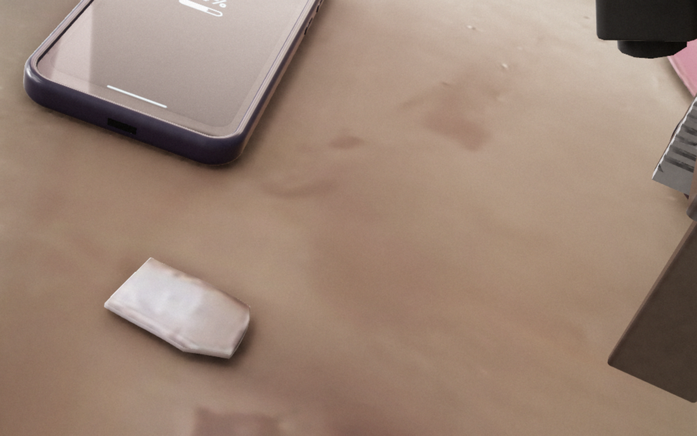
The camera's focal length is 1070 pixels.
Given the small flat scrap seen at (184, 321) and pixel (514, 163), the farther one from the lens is pixel (514, 163).
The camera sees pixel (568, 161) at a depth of 45 centimeters.
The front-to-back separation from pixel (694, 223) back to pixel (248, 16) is 21 centimeters.
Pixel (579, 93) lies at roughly 49 centimeters from the camera.
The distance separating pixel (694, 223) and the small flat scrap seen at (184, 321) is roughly 15 centimeters.
